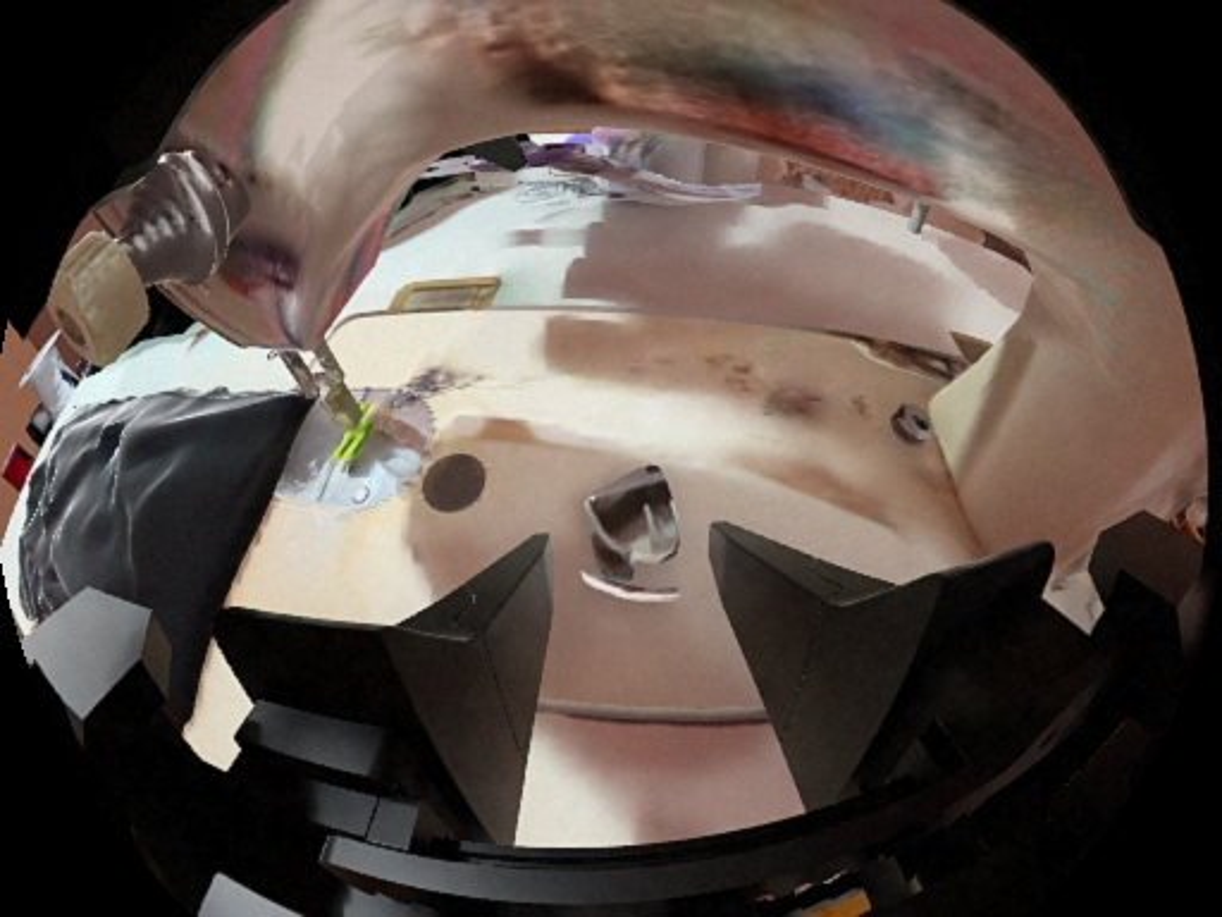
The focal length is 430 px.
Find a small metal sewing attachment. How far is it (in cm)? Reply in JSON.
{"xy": [624, 536], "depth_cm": 13.2}
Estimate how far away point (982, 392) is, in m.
0.139
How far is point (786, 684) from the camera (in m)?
0.066
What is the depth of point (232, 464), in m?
0.139
